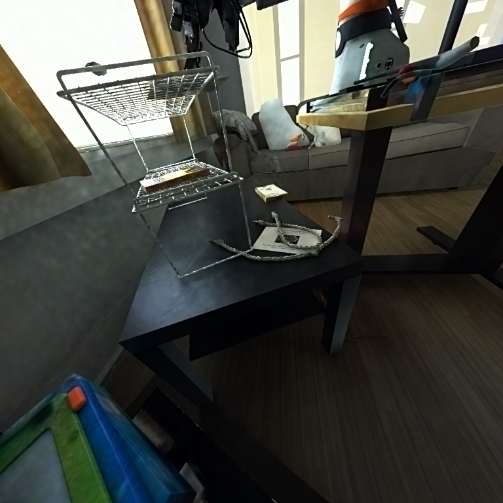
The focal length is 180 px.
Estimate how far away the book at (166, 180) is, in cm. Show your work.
Physical size ~ 18.7 cm
Opposite edges: (142, 187), (209, 169)
Size in the image = sqrt((209 - 142)**2 + (187 - 169)**2) = 69 px
Depth = focal length * physical size / size in the image = 180 * 18.7 / 69 = 48.8 cm
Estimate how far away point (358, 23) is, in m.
0.440
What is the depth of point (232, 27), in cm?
46.8
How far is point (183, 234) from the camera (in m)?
0.661
